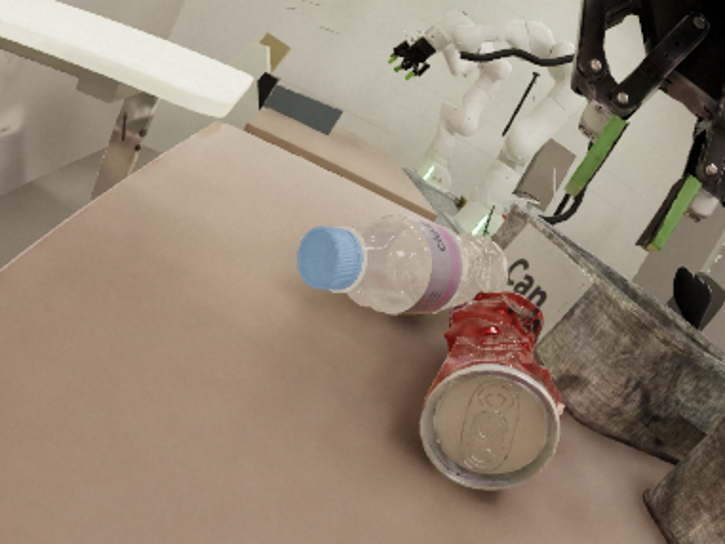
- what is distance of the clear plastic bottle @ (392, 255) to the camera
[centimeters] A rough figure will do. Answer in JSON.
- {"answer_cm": 25}
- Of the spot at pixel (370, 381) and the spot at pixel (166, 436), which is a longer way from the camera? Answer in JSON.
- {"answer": "spot at pixel (370, 381)"}
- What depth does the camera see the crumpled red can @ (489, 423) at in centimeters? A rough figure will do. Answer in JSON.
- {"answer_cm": 17}
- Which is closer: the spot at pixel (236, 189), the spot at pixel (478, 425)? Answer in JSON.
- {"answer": "spot at pixel (478, 425)"}
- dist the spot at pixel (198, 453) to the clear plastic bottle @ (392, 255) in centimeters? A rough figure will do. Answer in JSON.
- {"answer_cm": 15}
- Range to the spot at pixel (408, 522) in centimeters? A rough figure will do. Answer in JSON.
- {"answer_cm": 14}
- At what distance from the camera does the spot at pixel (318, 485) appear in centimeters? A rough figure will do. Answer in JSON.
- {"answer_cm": 14}
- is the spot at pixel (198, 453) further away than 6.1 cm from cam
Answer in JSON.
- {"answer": true}
